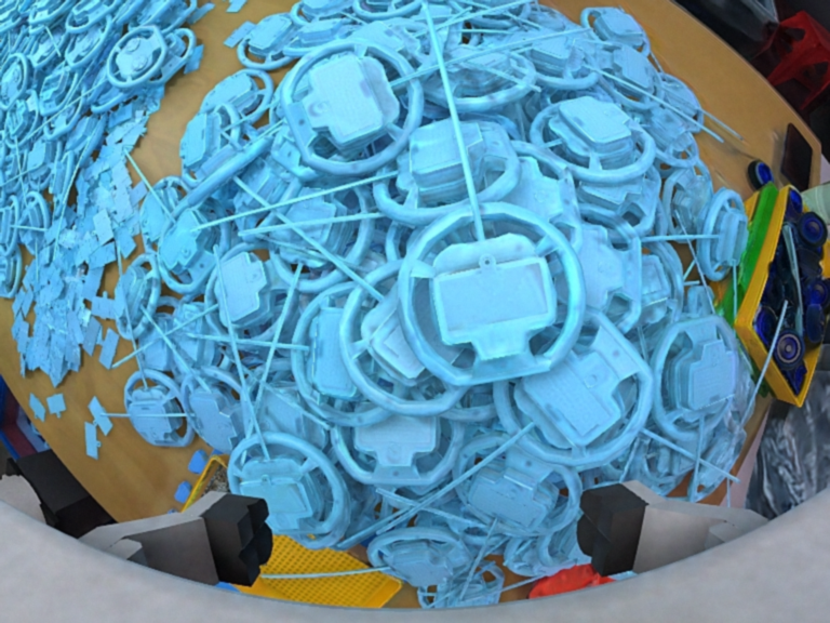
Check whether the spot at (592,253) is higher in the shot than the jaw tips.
Yes.
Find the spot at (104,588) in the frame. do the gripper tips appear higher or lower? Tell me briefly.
In the frame, the gripper tips appear higher than the spot at (104,588).
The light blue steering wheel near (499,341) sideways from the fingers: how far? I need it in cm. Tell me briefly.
4.1cm right, more or less.
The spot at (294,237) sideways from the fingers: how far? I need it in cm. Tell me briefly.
9.8cm left, more or less.
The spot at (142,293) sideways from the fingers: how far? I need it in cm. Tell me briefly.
31.4cm left, more or less.
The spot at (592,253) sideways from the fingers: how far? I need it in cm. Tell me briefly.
11.8cm right, more or less.
